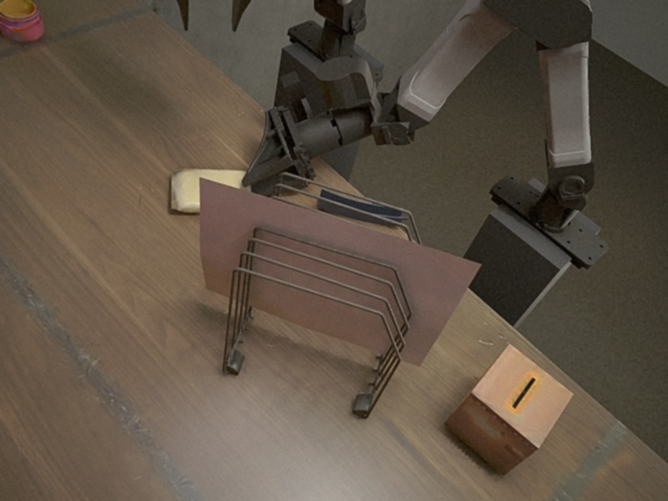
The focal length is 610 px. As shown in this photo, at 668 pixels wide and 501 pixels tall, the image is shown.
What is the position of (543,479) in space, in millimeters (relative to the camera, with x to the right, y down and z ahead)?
(248, 272, 725)

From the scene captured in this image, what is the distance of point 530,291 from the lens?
1.01 metres

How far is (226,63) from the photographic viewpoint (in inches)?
68.00

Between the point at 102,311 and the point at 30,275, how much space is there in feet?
0.34

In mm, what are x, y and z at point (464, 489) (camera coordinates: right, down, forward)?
(150, 274, 700)

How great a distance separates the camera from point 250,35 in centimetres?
171.9

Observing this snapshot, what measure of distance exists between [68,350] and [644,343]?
1.87 meters

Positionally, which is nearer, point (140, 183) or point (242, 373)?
point (242, 373)

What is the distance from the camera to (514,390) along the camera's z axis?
68.5 centimetres

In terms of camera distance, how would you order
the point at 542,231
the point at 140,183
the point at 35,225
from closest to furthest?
1. the point at 35,225
2. the point at 140,183
3. the point at 542,231

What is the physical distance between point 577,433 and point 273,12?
1.40 meters

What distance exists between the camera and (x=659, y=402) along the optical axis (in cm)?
188.0

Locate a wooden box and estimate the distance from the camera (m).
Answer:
(486, 424), 0.684 m

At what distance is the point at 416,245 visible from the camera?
0.58 meters

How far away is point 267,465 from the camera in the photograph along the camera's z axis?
0.67 m

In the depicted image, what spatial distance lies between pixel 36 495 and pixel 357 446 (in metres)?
0.34

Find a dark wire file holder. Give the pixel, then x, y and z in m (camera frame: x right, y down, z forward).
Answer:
[236, 358], at (-0.116, 0.128, 0.723)

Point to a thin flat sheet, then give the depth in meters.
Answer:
(437, 292), 0.621 meters

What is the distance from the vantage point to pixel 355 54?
45.72 inches

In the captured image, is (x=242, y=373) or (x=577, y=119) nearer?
(x=242, y=373)
